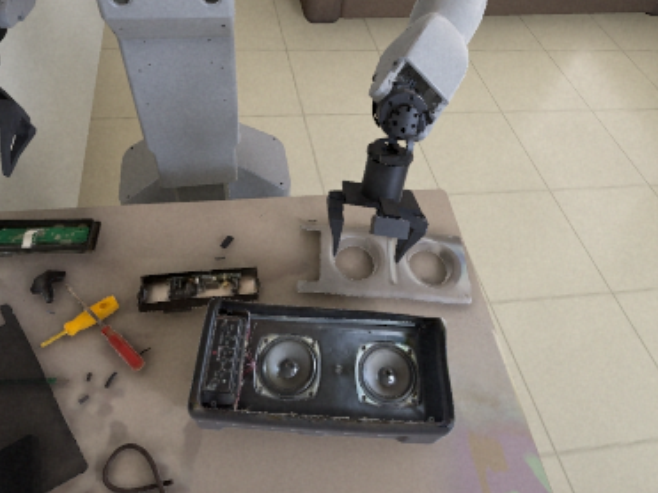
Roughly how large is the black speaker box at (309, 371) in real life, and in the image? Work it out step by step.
Real size ~ 29.9 cm
Endpoints: (195, 362), (450, 383)
Size in pixels = sqrt((450 - 195)**2 + (383 - 362)**2) = 256 px
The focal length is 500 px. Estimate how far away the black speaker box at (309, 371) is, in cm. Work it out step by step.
Distance from the camera = focal length * real size / size in pixels = 500 * 29.9 / 256 = 58.4 cm
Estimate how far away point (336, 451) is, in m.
0.65
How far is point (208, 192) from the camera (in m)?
1.16
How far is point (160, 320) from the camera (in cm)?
74.1
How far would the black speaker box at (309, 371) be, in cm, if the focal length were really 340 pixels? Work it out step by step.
Distance from the camera = focal length * real size / size in pixels = 340 * 29.9 / 256 = 39.7 cm
